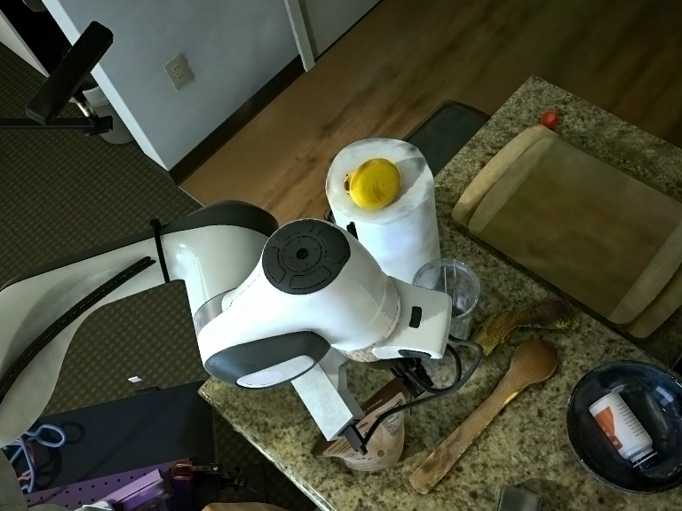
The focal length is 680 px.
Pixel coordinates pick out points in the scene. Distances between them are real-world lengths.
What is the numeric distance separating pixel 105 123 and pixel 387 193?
0.500 metres

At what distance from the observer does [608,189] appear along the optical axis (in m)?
1.274

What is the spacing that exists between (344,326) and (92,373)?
187.5 centimetres

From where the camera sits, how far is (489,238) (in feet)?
4.150

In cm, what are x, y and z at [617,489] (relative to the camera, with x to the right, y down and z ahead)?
(36.9, 31.2, 89.2)

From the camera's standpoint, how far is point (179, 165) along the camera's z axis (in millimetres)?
2516

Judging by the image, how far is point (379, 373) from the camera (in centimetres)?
108.6

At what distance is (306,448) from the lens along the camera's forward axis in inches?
41.25

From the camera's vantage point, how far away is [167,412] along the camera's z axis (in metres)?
1.362

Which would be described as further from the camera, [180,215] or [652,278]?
[180,215]

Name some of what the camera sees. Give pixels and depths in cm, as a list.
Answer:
- white pill bottle (615,417): 93.9 cm
- wooden spoon (524,365): 104.5 cm
- wooden cutting board (593,210): 125.8 cm

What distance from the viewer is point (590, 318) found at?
1.074 meters

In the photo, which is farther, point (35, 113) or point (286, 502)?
point (286, 502)

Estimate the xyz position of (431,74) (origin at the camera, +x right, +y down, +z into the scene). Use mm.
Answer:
(353, -710, 2642)

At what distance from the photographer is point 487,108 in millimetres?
2517

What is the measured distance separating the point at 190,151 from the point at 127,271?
1990mm

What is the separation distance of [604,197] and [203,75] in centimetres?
155.3

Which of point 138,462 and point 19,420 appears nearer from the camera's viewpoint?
point 19,420
